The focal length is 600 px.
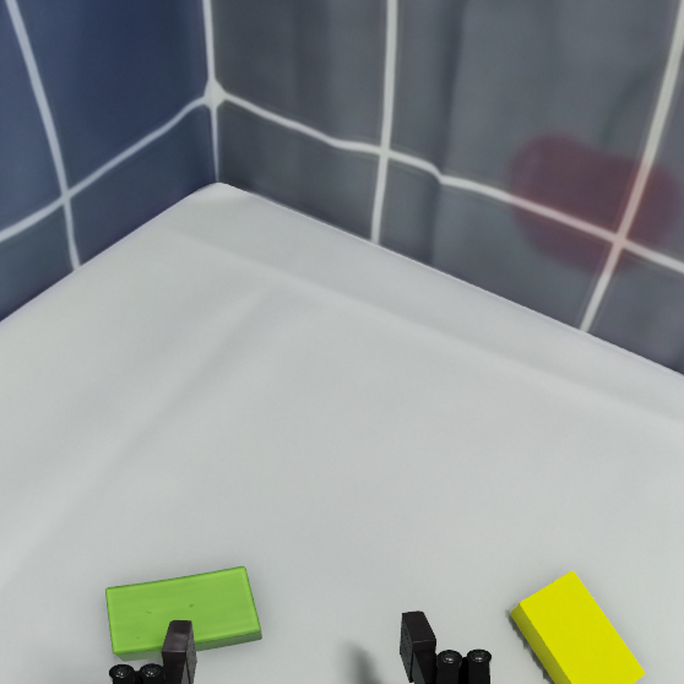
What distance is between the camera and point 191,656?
0.173 m

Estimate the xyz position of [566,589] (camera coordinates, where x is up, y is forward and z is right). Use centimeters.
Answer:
(-11.0, 23.5, 9.7)

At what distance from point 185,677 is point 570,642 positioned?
15.3 cm

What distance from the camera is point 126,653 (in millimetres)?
207

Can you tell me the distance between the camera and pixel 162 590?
0.745 feet

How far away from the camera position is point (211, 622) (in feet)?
0.722

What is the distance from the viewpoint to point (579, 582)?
237 mm

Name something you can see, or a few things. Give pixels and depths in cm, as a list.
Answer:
- yellow long block (596,678): 20.6 cm
- green block (210,595): 22.8 cm

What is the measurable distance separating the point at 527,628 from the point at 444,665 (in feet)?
0.294

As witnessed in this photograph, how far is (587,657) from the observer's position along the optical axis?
0.213m

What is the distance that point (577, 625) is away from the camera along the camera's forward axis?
0.732 feet

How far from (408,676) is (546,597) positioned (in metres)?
0.087

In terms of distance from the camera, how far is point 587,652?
0.215 m

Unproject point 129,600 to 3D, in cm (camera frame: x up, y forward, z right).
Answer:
(-10.9, 22.2, -8.4)
